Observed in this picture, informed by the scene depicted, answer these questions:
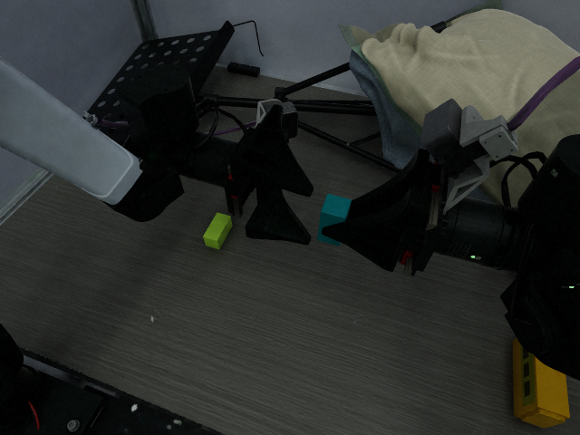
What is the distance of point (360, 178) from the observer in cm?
67.8

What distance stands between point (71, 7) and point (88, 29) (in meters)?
0.054

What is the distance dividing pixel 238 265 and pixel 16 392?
0.968ft

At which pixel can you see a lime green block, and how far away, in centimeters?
(223, 224), 57.8 centimeters

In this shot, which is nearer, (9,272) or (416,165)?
(416,165)

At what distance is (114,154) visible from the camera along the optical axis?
345 mm

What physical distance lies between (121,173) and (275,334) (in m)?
0.284

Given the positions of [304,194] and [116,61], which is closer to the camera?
[304,194]

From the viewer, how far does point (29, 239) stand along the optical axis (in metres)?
0.590

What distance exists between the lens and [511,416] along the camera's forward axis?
440 millimetres

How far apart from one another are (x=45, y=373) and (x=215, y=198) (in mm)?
342

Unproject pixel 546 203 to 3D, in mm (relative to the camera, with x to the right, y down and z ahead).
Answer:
(187, -10, 268)

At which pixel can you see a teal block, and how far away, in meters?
[333,216], 0.364 meters

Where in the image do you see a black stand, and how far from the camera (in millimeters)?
(218, 44), 761 millimeters

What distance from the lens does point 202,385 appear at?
458 mm

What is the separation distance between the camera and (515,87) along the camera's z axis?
1.446 feet

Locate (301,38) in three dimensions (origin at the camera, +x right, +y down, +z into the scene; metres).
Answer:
(0.025, -0.397, 0.819)

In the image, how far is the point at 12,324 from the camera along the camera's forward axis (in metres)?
0.504

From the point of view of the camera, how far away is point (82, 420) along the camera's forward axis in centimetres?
41.5

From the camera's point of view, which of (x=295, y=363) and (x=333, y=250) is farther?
(x=333, y=250)
